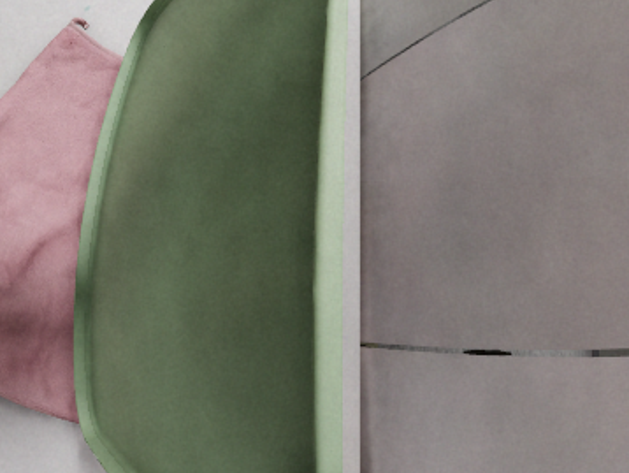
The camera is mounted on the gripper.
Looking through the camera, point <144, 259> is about 0.170 meters away.
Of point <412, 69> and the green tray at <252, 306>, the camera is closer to the green tray at <252, 306>.
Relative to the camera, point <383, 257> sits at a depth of 0.456 meters.
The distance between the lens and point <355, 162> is 0.502 meters.
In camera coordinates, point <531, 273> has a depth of 0.285 meters.
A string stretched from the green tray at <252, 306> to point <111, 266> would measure 0.158 meters.
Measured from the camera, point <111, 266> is 0.214 meters away.
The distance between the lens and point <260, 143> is 0.115 meters.
